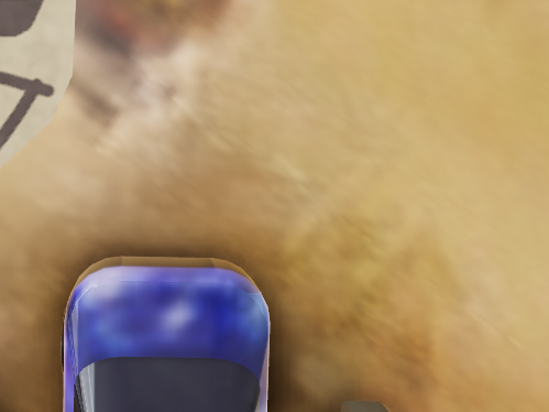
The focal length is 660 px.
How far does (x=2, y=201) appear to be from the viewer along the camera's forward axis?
0.10 m

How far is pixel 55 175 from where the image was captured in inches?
4.04

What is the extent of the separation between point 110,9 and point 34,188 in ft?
0.10

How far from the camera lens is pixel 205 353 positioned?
96mm

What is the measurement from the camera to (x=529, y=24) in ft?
0.38

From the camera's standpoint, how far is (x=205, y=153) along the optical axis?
10.7cm

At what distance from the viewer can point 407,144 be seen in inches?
4.47

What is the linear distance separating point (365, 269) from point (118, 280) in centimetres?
4.2

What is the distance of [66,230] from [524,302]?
7.6 cm

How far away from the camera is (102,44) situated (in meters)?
0.10

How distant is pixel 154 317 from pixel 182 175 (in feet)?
0.08

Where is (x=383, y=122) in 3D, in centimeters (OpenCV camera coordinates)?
(1.7, -1.4, 11.2)

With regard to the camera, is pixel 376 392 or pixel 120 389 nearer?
pixel 120 389

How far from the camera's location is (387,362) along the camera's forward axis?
0.388ft

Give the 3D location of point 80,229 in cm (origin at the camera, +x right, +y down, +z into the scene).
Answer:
(-3.2, 0.4, 10.5)

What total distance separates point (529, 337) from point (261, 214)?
4.9 centimetres

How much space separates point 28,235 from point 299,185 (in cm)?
4.5

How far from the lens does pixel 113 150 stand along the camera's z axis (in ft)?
0.34

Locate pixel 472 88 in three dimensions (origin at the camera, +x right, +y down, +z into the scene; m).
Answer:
(0.031, -0.019, 0.114)
